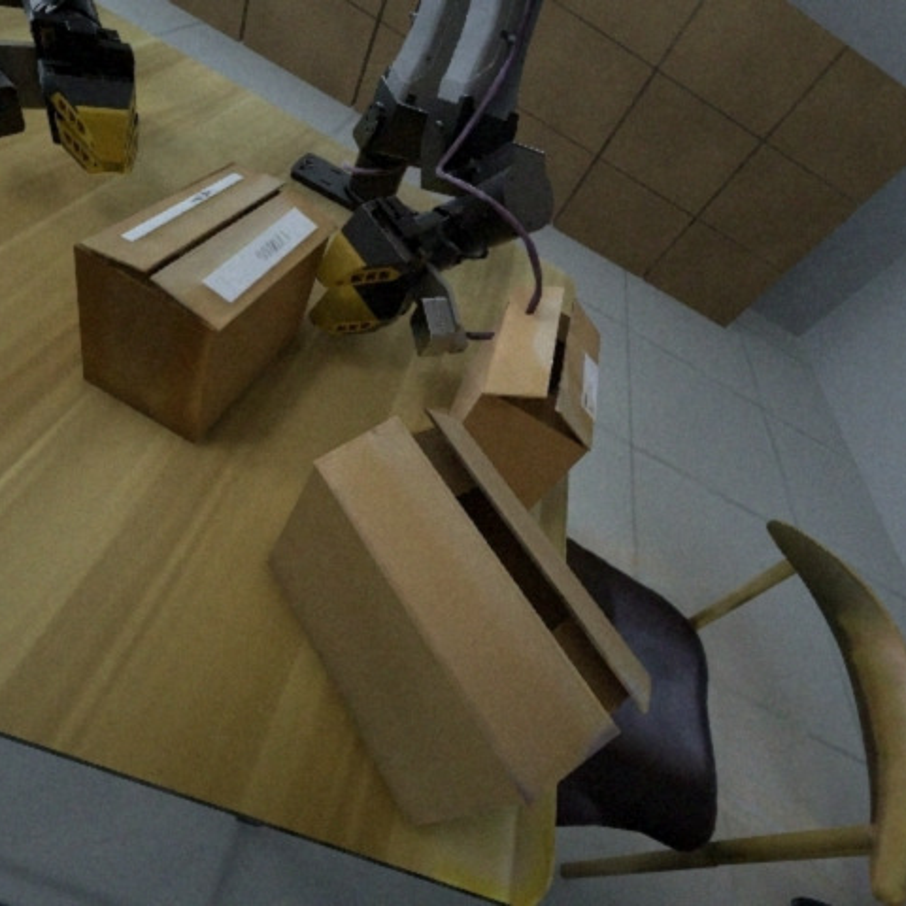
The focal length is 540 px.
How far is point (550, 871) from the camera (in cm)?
34.2
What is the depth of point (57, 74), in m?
0.428
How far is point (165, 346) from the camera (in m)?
0.348
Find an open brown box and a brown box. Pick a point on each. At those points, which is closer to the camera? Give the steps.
Open brown box: pixel (474, 620), depth: about 25.9 cm
Brown box: pixel (246, 274), depth: about 35.6 cm
Compare the depths: 25.9 < 35.6
Closer: open brown box
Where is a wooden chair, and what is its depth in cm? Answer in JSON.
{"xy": [676, 759], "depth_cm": 77.2}
